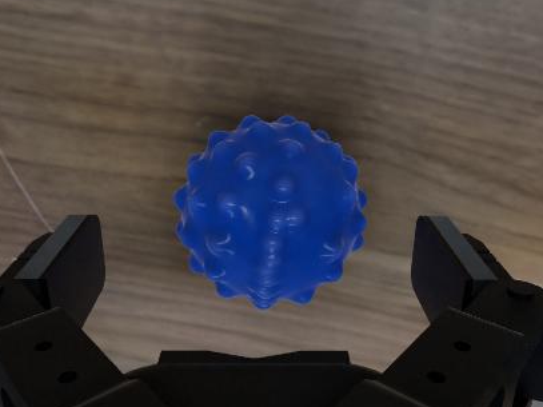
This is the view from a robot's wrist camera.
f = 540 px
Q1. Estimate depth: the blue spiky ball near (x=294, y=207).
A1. Around 14.8 cm

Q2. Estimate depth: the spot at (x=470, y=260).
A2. Around 11.9 cm

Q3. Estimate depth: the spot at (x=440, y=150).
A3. Around 20.1 cm

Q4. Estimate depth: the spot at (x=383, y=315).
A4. Around 22.8 cm

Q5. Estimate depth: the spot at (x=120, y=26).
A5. Around 18.7 cm

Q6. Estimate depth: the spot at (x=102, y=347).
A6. Around 23.7 cm

